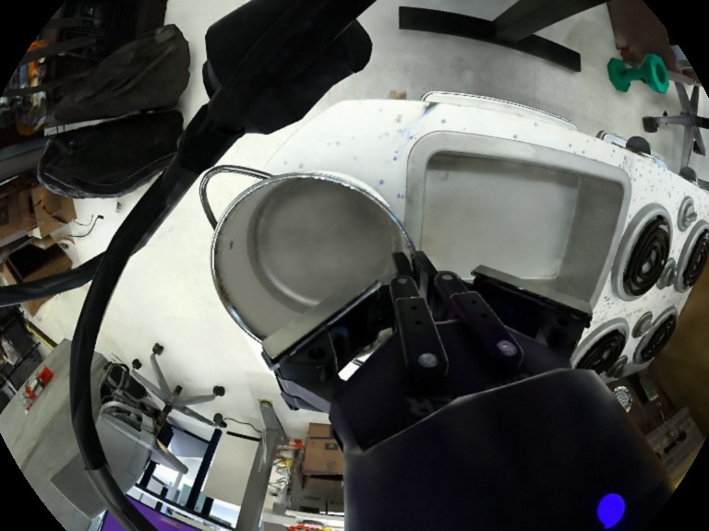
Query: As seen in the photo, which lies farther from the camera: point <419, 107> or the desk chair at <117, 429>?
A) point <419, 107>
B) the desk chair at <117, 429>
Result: B)
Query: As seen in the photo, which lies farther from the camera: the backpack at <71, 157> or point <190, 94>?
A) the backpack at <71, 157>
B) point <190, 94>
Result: B)
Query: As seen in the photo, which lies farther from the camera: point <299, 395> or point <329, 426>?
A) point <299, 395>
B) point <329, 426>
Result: B)
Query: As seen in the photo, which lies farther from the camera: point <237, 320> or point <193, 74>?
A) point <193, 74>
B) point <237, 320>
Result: A)
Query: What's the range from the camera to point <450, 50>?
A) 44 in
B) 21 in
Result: B)
